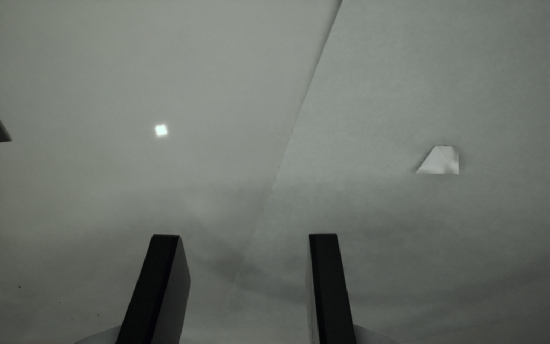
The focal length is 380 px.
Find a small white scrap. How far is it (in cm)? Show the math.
Pixel: (442, 156)
Opposite edges: (437, 145), (437, 173)
Apparent span = 173 - 145 = 28 px
Physical span ~ 1.1 cm
Distance from the camera = focal length * physical span / apparent span = 380 * 1.1 / 28 = 14.9 cm
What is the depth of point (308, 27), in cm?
11.8
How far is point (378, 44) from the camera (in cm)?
11.9
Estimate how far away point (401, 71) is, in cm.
12.5
